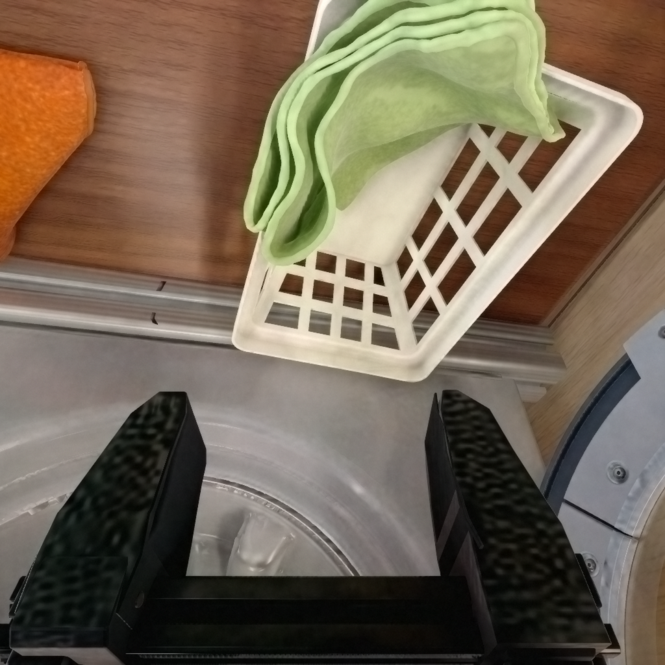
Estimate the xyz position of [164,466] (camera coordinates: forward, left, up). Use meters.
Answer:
(0.083, 0.031, -0.025)

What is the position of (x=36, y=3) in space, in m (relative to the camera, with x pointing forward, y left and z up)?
(0.160, 0.107, 0.118)

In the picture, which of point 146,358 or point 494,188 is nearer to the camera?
point 494,188

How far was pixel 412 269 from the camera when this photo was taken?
23.2 centimetres

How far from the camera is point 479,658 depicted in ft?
0.233

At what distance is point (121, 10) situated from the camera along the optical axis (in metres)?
0.162

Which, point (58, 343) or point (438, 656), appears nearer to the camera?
point (438, 656)

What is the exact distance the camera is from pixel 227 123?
19.3 centimetres

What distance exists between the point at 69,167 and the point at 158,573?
19.8cm

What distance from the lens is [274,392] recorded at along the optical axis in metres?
0.232

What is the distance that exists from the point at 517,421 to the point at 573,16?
188 mm

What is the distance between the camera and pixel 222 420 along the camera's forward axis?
22.0 cm

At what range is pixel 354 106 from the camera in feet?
0.418

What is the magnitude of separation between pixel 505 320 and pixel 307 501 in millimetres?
169

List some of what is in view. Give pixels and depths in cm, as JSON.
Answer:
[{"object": "green rag", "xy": [319, 156], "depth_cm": 12.1}, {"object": "white basket", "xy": [400, 186], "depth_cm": 21.5}]

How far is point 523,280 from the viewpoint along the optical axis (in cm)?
26.4

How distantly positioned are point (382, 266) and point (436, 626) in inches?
7.78

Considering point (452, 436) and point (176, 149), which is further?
point (176, 149)
